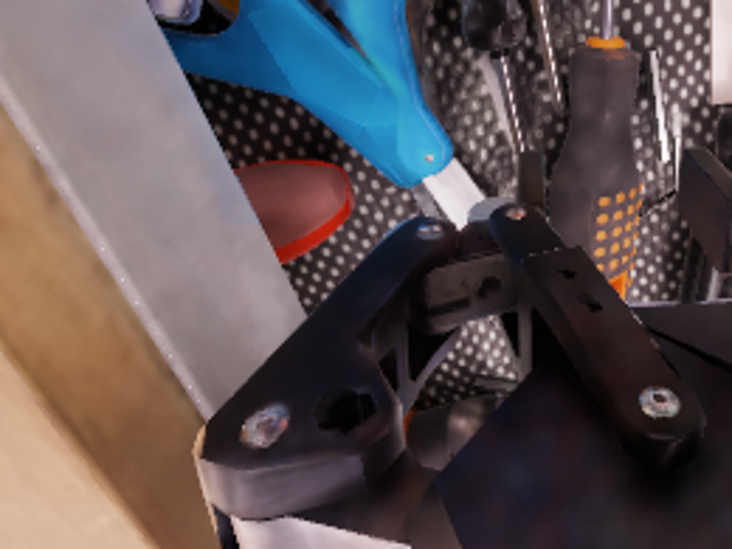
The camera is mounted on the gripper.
Checking the spot at (85, 420) against the spot at (561, 181), the farther from the camera turns out to be the spot at (561, 181).
The distance from the camera to the spot at (249, 97) is 0.195 meters.
The spot at (465, 60) appears at a camera distance of 0.168 meters.
The spot at (536, 49) lies at roughly 0.159 meters from the camera.
Seen from the camera, of the spot at (547, 494) and the spot at (254, 288) the further one is the spot at (254, 288).
